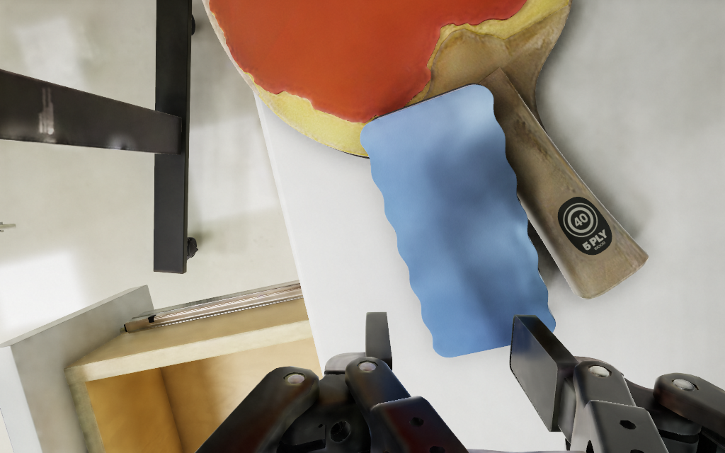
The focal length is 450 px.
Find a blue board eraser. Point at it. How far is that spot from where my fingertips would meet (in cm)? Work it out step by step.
Where the fingertips would meet: at (447, 337), depth ≈ 16.8 cm
Blue board eraser: at (474, 188), depth ≈ 17.3 cm
Ahead = object depth - fingertip depth = 17.3 - 16.8 = 0.5 cm
Right of the fingertips ≈ 1.1 cm
Down from the fingertips ≈ -5.5 cm
Straight-line distance = √(ahead² + right² + down²) = √(0.5² + 1.1² + (-5.5)²) = 5.6 cm
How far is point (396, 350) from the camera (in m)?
0.22
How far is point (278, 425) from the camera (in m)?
0.10
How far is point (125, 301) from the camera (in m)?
0.40
